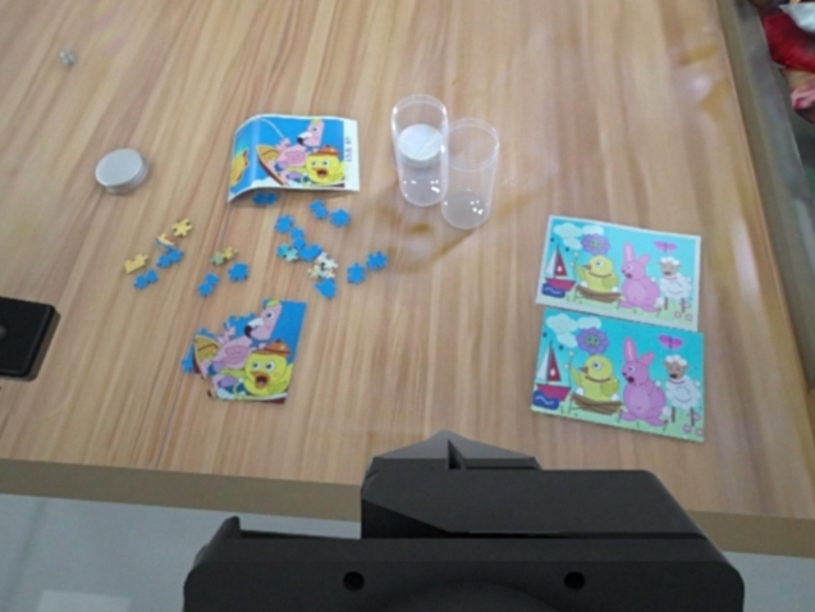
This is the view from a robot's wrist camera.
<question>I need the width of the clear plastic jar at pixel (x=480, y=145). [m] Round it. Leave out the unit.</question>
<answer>0.05</answer>
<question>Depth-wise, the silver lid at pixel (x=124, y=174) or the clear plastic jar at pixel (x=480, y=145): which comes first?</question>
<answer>clear plastic jar</answer>
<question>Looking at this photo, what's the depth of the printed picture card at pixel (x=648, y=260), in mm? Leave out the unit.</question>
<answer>503</answer>
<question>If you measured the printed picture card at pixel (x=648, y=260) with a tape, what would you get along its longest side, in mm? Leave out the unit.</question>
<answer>157</answer>
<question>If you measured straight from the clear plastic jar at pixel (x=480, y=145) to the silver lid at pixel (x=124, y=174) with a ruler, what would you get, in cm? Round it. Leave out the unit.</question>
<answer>41</answer>
